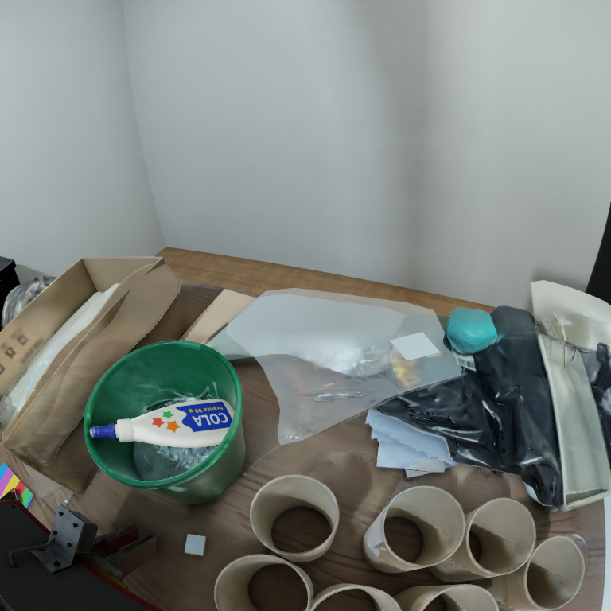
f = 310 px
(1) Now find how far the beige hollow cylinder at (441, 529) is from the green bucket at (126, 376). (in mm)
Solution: 332 millimeters
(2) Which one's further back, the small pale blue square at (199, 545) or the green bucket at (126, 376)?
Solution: The green bucket
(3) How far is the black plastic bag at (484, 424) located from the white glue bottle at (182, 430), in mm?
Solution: 301 millimeters
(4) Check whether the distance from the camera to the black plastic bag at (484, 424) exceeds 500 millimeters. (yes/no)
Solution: No
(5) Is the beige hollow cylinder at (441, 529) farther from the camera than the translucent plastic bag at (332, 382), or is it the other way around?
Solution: The translucent plastic bag
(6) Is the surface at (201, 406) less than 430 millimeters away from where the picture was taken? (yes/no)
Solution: Yes
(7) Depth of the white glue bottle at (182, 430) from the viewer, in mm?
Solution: 254 millimeters
